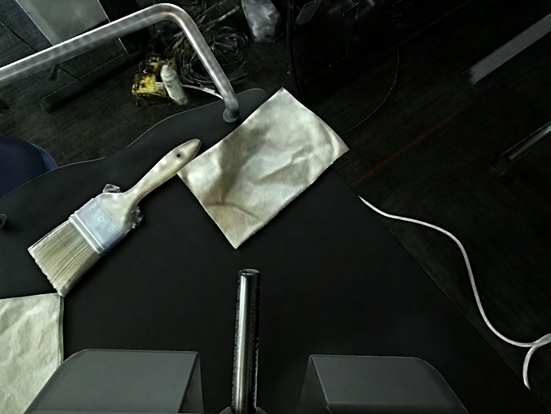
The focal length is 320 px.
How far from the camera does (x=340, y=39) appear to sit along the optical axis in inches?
51.47

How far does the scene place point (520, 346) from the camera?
934 mm

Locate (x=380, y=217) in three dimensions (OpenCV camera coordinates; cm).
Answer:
(33.8, 3.5, 106.0)

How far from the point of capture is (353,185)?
3.604ft

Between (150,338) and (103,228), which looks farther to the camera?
(103,228)

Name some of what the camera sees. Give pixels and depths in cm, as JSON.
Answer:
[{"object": "paint brush", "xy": [72, 254], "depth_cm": 30.9}, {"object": "wrinkled paper", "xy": [300, 140], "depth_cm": 34.7}, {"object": "dark rod", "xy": [239, 398], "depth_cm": 12.3}]

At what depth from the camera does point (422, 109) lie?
119.3cm

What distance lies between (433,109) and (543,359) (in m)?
0.833

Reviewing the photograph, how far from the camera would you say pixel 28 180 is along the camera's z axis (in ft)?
1.859

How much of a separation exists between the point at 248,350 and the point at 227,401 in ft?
0.654

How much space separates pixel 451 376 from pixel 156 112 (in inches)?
47.74

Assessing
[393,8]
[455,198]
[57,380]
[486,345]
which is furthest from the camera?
[393,8]

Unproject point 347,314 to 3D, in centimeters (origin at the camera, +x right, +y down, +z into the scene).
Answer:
(6.7, 10.1, 30.4)

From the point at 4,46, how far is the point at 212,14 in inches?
35.66

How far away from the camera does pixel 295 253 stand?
1.062ft

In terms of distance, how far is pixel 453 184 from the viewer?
1.096 m

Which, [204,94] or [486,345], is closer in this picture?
[486,345]

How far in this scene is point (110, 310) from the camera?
1.005 ft
